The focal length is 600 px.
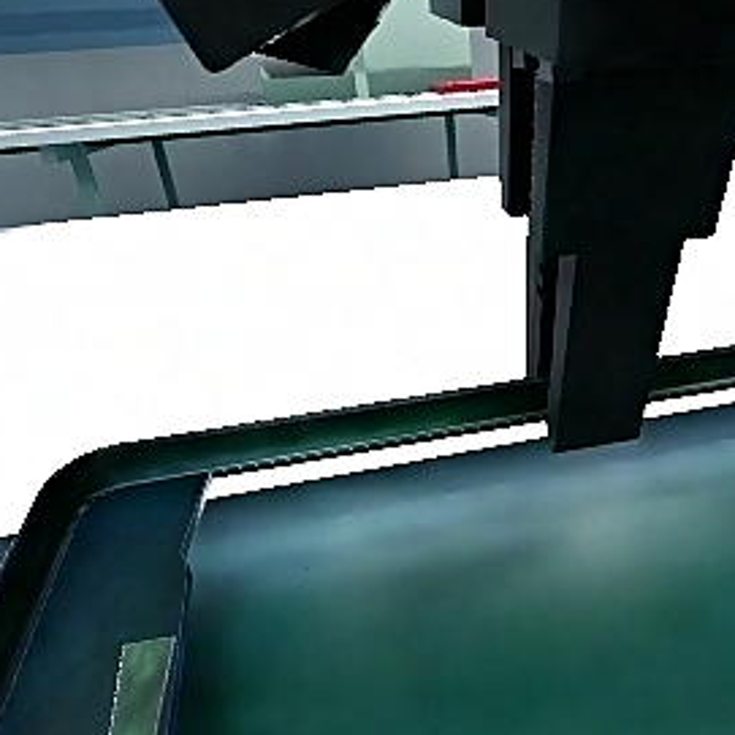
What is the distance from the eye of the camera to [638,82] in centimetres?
6.2

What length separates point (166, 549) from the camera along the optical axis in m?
0.090

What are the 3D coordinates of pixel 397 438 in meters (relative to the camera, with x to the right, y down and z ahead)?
(0.007, 0.012, 0.103)

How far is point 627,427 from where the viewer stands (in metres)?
0.096

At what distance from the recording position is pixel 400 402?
101 mm

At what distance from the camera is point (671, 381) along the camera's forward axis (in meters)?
0.102

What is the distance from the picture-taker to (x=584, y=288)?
78mm

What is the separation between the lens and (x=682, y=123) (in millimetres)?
65

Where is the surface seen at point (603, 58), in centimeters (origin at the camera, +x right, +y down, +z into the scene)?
(1.9, -2.4, 4.4)

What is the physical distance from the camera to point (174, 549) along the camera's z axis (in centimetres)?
9.0

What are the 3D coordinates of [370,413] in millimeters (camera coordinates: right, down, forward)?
(3, 8, 101)

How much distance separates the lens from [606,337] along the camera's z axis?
0.274 ft
